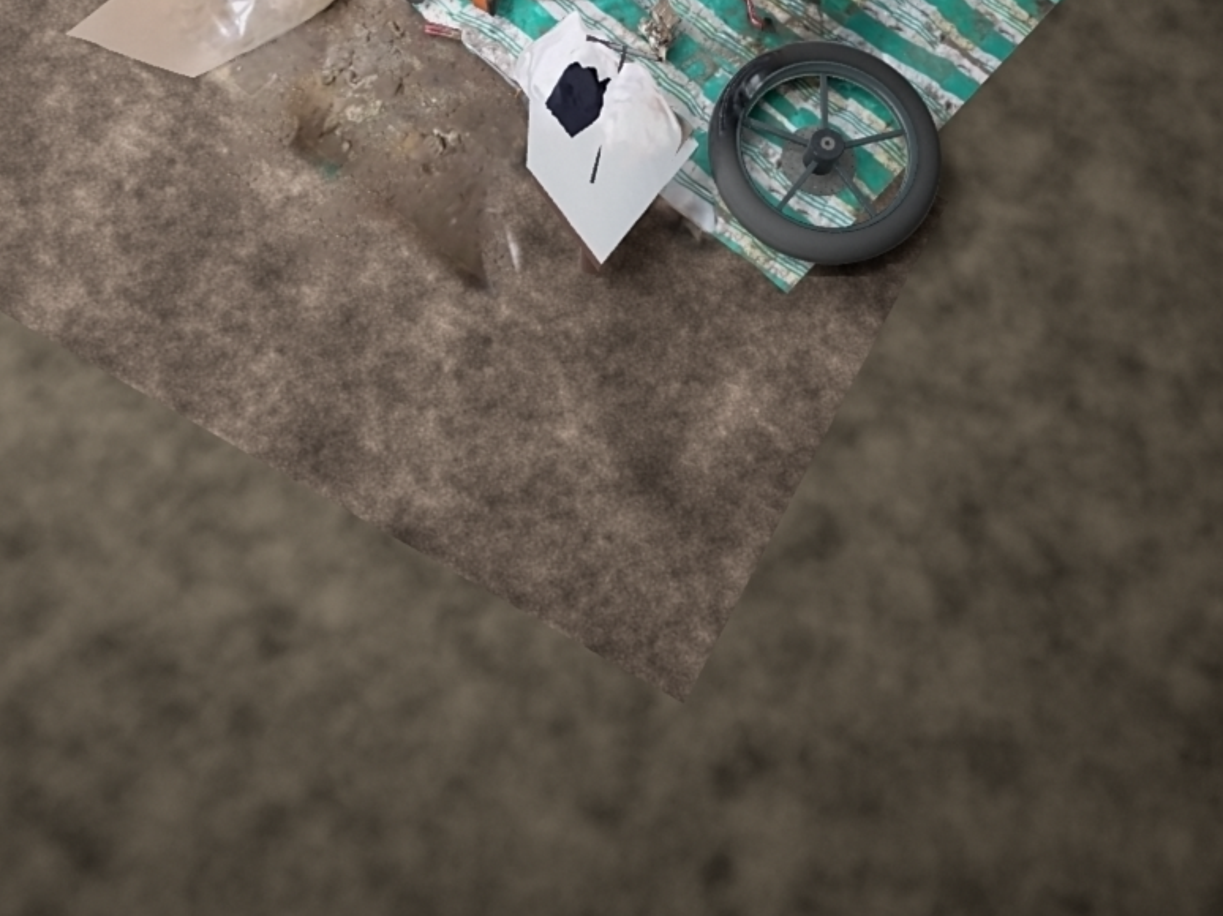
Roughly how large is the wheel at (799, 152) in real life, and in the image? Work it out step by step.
Actual span ≈ 53.7 cm
Edge pixels: (708, 152), (941, 152)
Span in the image = 941 - 708 = 233 px
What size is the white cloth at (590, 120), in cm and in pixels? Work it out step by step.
Actual span ≈ 44.4 cm
Edge pixels: (531, 43), (652, 202)
Span in the image = √((652 - 531)² + (202 - 43)²) = 200 px
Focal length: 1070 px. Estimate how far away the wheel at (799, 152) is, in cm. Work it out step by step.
Depth = focal length × actual span / span in the image = 1070 × 53.7 / 233 = 246.6 cm
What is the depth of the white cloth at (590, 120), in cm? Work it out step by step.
Depth = focal length × actual span / span in the image = 1070 × 44.4 / 200 = 237.5 cm
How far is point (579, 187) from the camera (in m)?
2.25
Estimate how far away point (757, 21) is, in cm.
255.9
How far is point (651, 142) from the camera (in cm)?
228.3
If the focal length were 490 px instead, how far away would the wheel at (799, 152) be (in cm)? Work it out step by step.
Depth = focal length × actual span / span in the image = 490 × 53.7 / 233 = 112.9 cm
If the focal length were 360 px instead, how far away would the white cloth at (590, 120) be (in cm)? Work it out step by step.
Depth = focal length × actual span / span in the image = 360 × 44.4 / 200 = 79.9 cm
